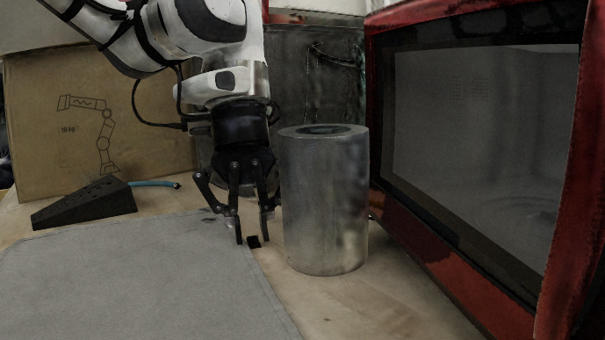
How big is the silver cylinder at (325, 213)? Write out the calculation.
Actual size: about 17.4 cm
Endpoints: (322, 124), (328, 276)
Size in pixels = sqrt((328 - 322)^2 + (276 - 124)^2) = 152 px
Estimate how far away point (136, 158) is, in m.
0.760
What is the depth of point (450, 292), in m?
0.255
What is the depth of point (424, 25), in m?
0.289
